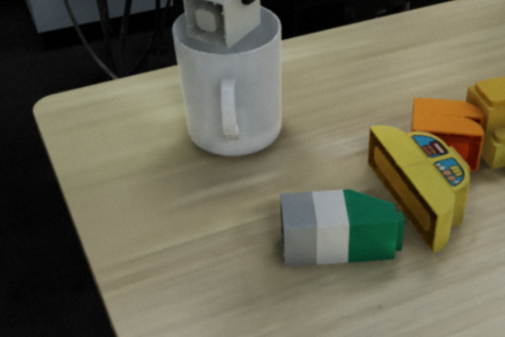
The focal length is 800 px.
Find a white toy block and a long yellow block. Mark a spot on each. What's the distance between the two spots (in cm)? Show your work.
White toy block: at (214, 4), depth ≈ 49.9 cm
Long yellow block: at (418, 155), depth ≈ 51.1 cm
Difference in the image plane ≈ 15.9 cm
Depth difference = 51.1 − 49.9 = 1.2 cm
Straight-line distance = √(difference in the image plane² + depth difference²) = √(15.9² + 1.2²) = 15.9 cm
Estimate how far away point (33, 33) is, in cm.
228.2
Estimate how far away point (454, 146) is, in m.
0.537
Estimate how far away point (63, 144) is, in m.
0.564
